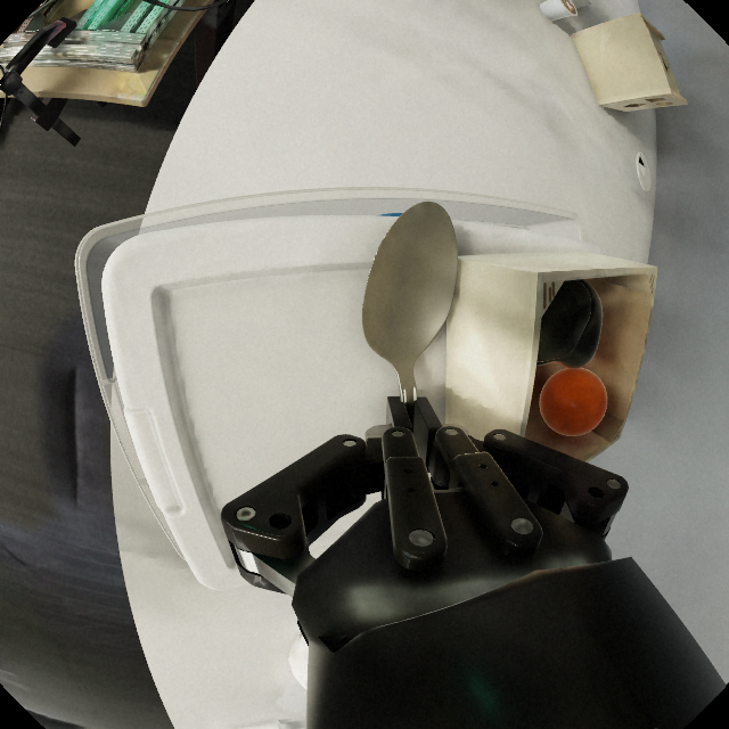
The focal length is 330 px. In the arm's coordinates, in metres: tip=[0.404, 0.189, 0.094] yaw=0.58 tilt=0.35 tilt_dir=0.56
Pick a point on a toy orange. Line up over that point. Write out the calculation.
Toy orange: pixel (582, 407)
Spot straight below the gripper: (394, 406)
Gap right in the image ≈ 0.114 m
Gap up in the image ≈ -0.004 m
Image right, in the arm's axes = (cos(yaw), sin(yaw)) = (cos(0.58), sin(0.58)) = (0.836, 0.548)
Image up, in the arm's axes = (-sin(yaw), cos(yaw)) = (-0.548, 0.836)
Move = gap right * image right + gap up * image up = 0.114 * (0.836, 0.548) + (-0.004) * (-0.548, 0.836) = (0.097, 0.059) m
Goal = tip + move = (0.404, 0.189) + (0.097, 0.059) = (0.501, 0.248) m
Length of the move = sqrt(0.097^2 + 0.059^2) = 0.114 m
Lined up already (within 0.02 m)? 0.114 >= 0.02, so no
